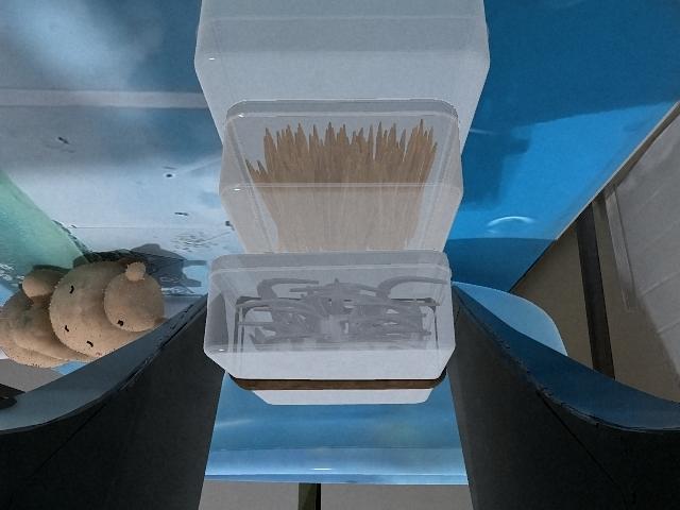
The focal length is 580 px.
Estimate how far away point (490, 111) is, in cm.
17.3
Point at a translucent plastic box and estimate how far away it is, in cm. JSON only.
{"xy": [255, 292], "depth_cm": 12.6}
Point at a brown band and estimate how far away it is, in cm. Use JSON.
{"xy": [350, 384], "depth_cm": 15.3}
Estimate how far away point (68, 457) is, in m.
0.071
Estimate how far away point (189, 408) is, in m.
0.118
